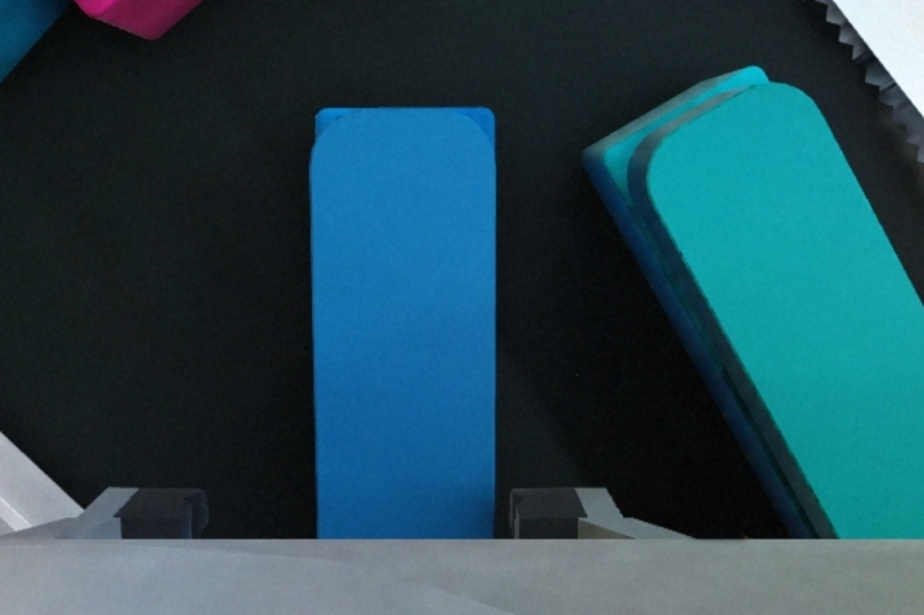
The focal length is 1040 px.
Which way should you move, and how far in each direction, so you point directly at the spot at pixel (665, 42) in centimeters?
right by 6.0 centimeters; up by 8.3 centimeters

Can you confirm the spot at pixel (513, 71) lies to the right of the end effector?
yes

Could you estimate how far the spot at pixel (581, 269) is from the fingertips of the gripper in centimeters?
~8.4 centimeters

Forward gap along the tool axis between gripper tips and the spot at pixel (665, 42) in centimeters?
~6.3 centimeters

